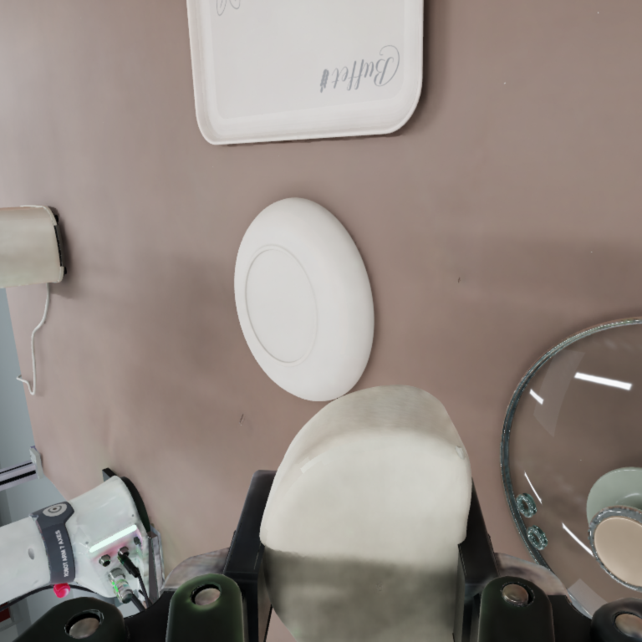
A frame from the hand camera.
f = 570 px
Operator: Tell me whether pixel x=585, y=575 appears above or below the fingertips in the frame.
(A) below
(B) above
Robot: (A)
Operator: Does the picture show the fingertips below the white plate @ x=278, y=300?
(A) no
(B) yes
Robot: (B)
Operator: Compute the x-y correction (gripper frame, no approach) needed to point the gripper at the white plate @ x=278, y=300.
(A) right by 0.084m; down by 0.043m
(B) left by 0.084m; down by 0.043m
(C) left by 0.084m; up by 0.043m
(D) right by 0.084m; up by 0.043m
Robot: (B)
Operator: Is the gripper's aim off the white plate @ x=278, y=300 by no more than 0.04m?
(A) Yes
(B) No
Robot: (B)
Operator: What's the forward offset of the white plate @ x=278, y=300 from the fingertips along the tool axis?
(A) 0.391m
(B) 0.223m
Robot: (A)
